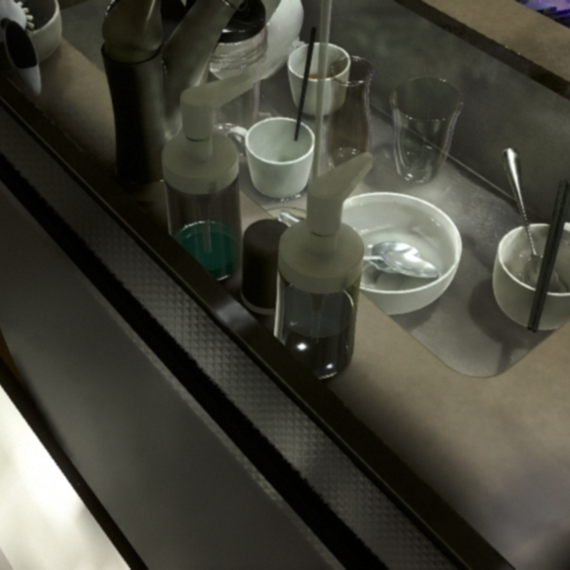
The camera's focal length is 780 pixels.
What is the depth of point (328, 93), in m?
1.08
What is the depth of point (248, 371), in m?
0.50
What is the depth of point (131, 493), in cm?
108.0
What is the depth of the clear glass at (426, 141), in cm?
98.2
